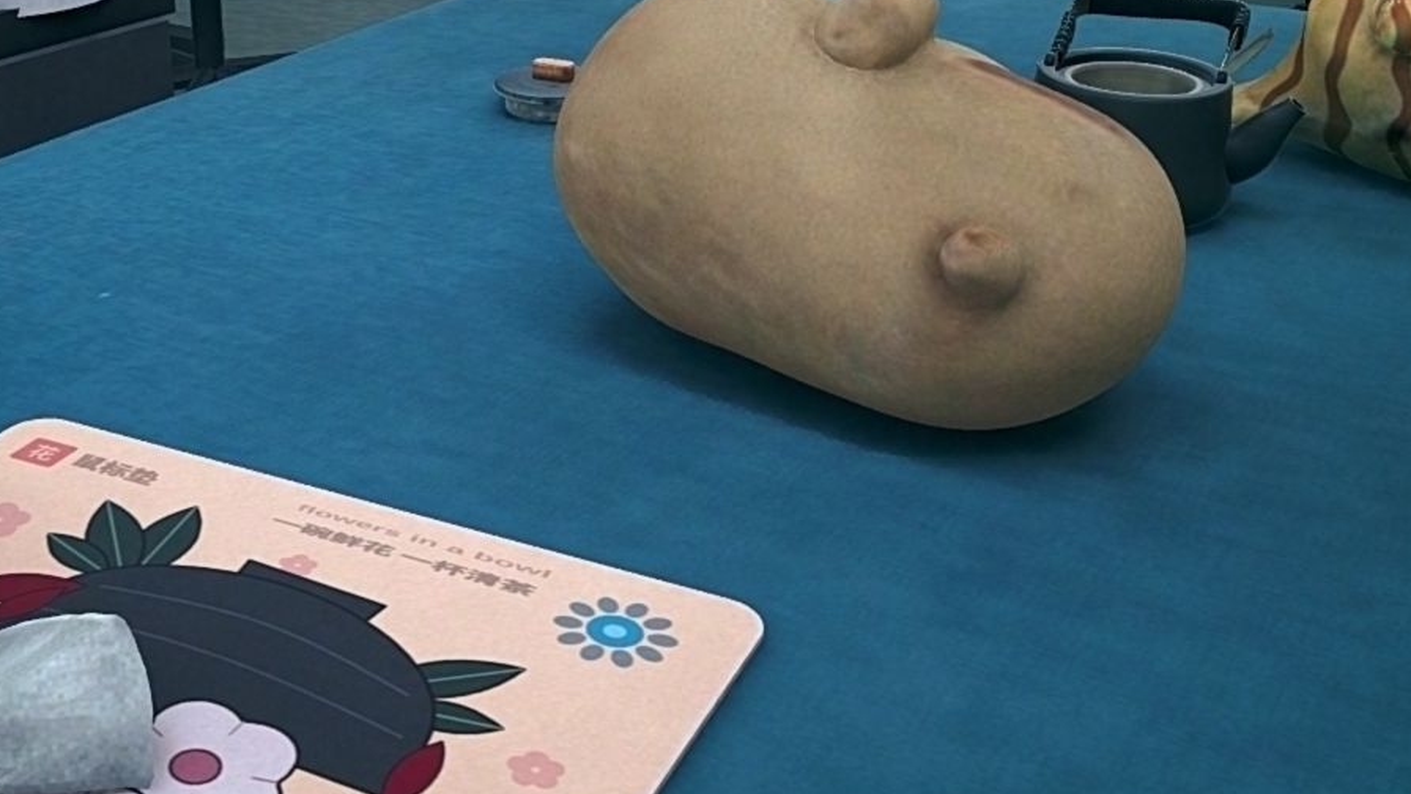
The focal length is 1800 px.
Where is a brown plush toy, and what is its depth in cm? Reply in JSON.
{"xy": [986, 240], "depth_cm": 53.7}
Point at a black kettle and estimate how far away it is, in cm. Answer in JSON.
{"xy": [1183, 137], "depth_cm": 74.8}
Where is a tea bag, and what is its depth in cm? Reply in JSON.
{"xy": [33, 727], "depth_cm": 43.3}
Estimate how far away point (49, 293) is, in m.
0.717
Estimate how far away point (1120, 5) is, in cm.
83.1
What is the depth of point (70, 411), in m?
0.623
